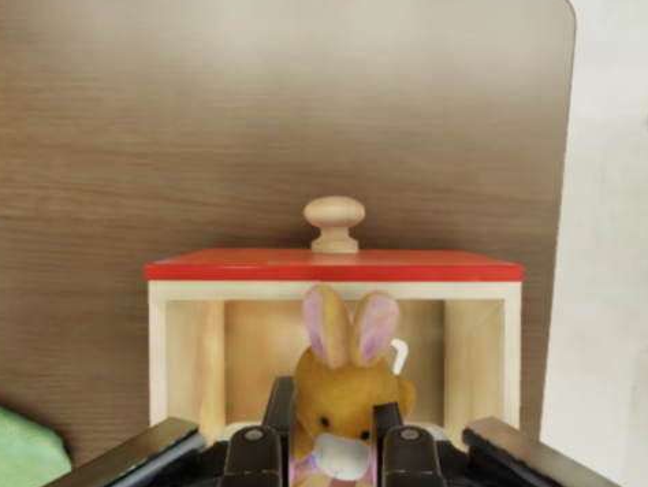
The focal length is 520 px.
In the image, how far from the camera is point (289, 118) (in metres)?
0.239

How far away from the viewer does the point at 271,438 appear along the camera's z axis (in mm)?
123

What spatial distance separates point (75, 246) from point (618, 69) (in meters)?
0.945

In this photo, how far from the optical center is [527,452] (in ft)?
0.357

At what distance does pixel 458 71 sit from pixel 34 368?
24.5 cm

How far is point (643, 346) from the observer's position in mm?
954

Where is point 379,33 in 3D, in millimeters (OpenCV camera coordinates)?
(25, -93, 233)

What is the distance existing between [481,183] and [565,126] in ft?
0.148

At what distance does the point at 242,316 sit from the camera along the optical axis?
0.243 metres

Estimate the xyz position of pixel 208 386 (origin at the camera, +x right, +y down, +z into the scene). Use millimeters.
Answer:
(-47, 58, 213)

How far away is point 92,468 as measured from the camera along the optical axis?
0.105 m

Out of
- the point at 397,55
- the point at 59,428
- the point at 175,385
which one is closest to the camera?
the point at 175,385

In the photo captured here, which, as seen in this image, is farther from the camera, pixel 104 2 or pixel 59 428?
pixel 59 428

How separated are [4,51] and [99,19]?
45 mm

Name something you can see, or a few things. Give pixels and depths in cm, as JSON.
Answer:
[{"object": "orange bunny doll", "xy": [332, 378], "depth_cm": 15.0}]

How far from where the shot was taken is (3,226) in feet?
0.816

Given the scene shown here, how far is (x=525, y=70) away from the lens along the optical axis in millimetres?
234

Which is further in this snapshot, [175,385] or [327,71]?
[327,71]
